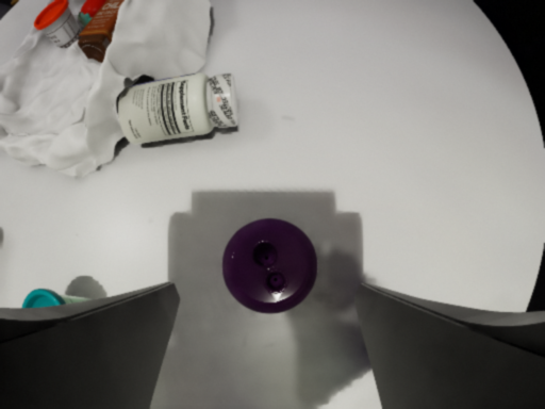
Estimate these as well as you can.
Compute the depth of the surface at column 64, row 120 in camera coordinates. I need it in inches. 8
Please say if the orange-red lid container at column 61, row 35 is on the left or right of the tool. left
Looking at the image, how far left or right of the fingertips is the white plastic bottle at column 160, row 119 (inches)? left: 3
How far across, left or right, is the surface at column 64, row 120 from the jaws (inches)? left: 8
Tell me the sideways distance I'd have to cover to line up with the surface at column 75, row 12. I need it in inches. left: 11
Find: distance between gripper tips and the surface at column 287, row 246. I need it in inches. 1
